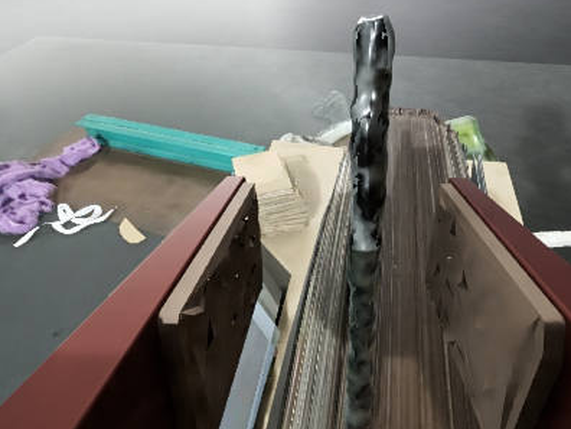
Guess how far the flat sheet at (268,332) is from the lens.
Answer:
10.5 in
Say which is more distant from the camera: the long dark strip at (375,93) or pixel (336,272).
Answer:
Pixel (336,272)
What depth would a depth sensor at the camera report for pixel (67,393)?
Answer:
1.1 in
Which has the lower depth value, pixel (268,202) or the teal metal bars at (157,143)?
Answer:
Pixel (268,202)
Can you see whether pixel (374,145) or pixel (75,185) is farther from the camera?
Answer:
Pixel (75,185)
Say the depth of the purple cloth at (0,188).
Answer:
53.3 in
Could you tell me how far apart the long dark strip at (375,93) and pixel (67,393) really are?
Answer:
2.2 in
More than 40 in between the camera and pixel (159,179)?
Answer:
Yes
